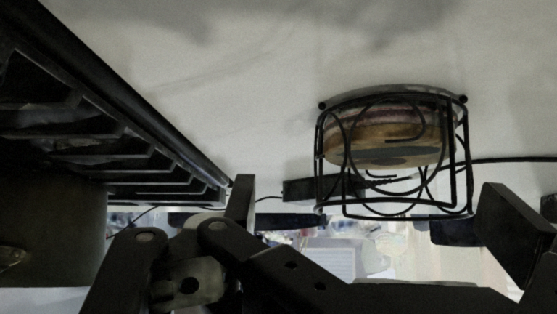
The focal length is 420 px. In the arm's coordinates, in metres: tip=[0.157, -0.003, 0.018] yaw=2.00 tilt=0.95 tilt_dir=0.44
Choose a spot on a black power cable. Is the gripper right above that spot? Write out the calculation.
Black power cable: pixel (482, 160)
Spot straight below the gripper: above the picture
Gap right in the picture ≈ 0.194 m
Gap up in the picture ≈ -0.275 m
Picture right, in the arm's axes = (cos(yaw), sin(yaw)) = (cos(2.00), sin(2.00)) = (-0.416, 0.909)
Picture up, in the arm's axes = (-sin(yaw), cos(yaw)) = (-0.909, -0.416)
Move = gap right × picture right + gap up × picture up = 0.194 × (-0.416, 0.909) + (-0.275) × (-0.909, -0.416) = (0.169, 0.291) m
Goal = tip + move = (0.157, -0.003) + (0.169, 0.291) = (0.326, 0.288) m
Distance to move = √(0.169² + 0.291²) = 0.337 m
Lined up (within 0.02 m)? 0.337 ≥ 0.02, so no
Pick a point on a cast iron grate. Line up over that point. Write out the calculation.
Cast iron grate: pixel (101, 127)
Spot straight below the gripper: above the picture
Gap right in the picture ≈ -0.165 m
Gap up in the picture ≈ -0.130 m
Picture right, in the arm's axes = (cos(yaw), sin(yaw)) = (cos(2.00), sin(2.00)) = (-0.416, 0.909)
Picture up, in the arm's axes = (-sin(yaw), cos(yaw)) = (-0.909, -0.416)
Move = gap right × picture right + gap up × picture up = -0.165 × (-0.416, 0.909) + (-0.130) × (-0.909, -0.416) = (0.187, -0.096) m
Goal = tip + move = (0.157, -0.003) + (0.187, -0.096) = (0.344, -0.099) m
Distance to move = √(0.187² + (-0.096)²) = 0.210 m
Lined up already (within 0.02 m)? 0.210 ≥ 0.02, so no
